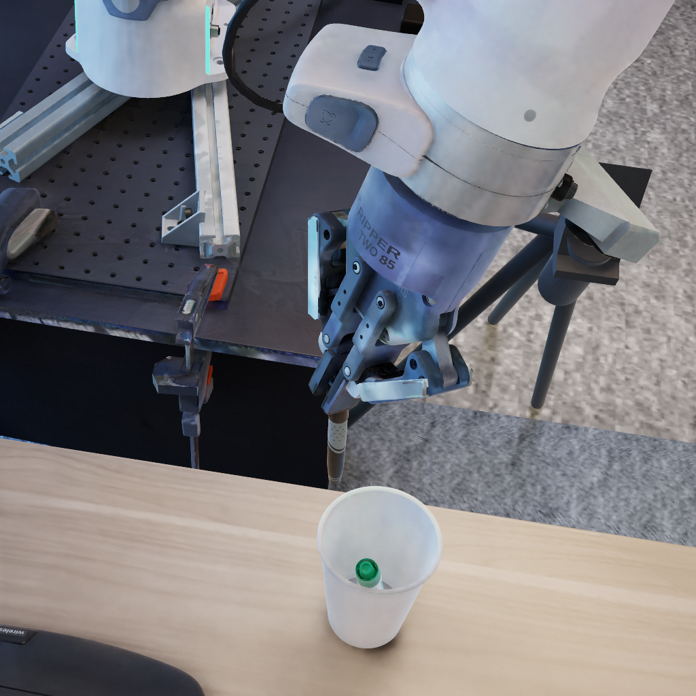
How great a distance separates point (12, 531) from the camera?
86.3 cm

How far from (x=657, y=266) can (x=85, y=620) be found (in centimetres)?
173.1

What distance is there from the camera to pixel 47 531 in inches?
34.08

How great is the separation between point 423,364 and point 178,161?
709 mm

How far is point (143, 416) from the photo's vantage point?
116.9 centimetres

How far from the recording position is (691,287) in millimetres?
2235

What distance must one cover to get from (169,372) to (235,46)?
507 mm

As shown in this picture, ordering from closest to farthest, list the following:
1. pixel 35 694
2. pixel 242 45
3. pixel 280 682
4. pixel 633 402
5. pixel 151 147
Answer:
1. pixel 35 694
2. pixel 280 682
3. pixel 151 147
4. pixel 242 45
5. pixel 633 402

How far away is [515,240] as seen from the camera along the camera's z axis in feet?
7.519

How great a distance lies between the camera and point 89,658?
768 millimetres

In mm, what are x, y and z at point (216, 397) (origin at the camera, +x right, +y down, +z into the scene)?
(-137, 51, 1122)

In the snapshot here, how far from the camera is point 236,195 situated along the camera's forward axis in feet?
3.594

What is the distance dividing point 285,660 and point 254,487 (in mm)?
159

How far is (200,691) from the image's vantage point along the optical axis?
760mm

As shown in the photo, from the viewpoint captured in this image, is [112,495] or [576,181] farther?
[112,495]

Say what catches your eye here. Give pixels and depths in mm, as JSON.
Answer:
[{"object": "white cup", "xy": [372, 530], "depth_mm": 818}, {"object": "dark marker", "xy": [335, 474], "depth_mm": 707}]

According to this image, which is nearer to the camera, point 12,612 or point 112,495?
point 12,612

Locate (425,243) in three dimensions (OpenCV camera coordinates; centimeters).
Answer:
(3.6, -4.8, 49.6)
